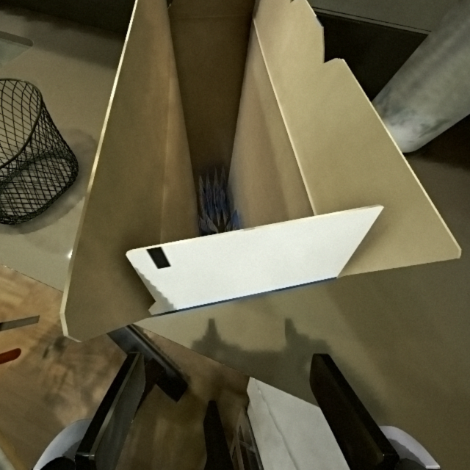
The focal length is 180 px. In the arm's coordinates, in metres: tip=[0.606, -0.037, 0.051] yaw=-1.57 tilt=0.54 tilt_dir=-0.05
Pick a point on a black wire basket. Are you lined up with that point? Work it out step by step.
Black wire basket: pixel (33, 216)
Where the gripper would land: (218, 315)
Offset right in the picture ≈ -0.296 m
Offset up in the picture ≈ 0.141 m
Picture right, in the arm's axes = (cos(yaw), sin(yaw)) = (cos(-1.57), sin(-1.57)) = (0.001, -1.000)
Picture up, in the arm's axes = (-sin(yaw), cos(yaw)) = (1.000, 0.001)
Move = offset right × picture right + offset up × picture up = -0.296 × (0.001, -1.000) + 0.141 × (1.000, 0.001) = (0.141, 0.296) m
Target = tip + move = (0.606, -0.037) + (0.141, 0.296) = (0.747, 0.259) m
Length of the move = √(0.141² + 0.296²) = 0.328 m
Lined up (within 0.02 m)? 0.328 ≥ 0.02, so no
